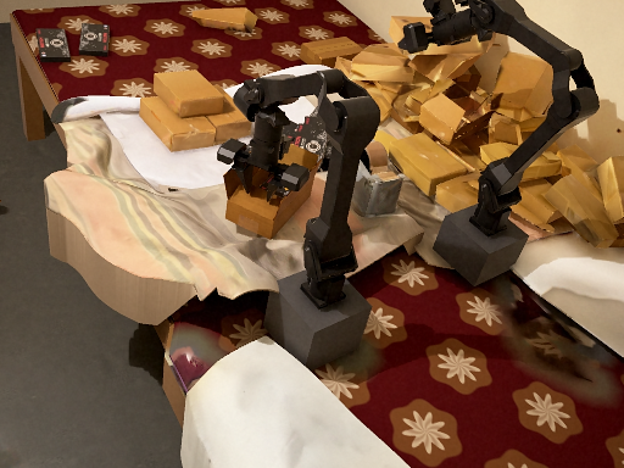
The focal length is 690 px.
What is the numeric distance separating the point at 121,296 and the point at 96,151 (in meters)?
0.41

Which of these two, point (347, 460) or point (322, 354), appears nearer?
point (347, 460)

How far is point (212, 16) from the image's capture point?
2354mm

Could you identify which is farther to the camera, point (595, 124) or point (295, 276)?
point (595, 124)

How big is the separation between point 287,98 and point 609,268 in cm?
92.6

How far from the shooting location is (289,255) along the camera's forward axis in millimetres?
1448

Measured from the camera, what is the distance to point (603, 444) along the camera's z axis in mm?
1331

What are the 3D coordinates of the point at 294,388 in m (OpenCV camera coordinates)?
(-0.032, 0.276, 1.242)

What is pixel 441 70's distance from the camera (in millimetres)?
1988

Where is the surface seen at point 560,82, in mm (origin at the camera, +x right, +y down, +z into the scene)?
(461, -282, 1290)

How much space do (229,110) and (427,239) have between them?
637mm

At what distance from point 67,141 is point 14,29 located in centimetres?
77.2

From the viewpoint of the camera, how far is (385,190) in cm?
156.5

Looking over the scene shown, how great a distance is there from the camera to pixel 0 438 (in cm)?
163.5

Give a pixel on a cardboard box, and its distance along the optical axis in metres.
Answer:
[591,213], 1.651 metres

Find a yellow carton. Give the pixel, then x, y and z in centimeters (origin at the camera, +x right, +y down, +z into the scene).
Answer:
(419, 162), at (28.1, -18.6, 180.9)

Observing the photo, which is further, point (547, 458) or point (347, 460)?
point (547, 458)

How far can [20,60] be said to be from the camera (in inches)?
90.60

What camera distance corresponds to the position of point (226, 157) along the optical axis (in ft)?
4.59
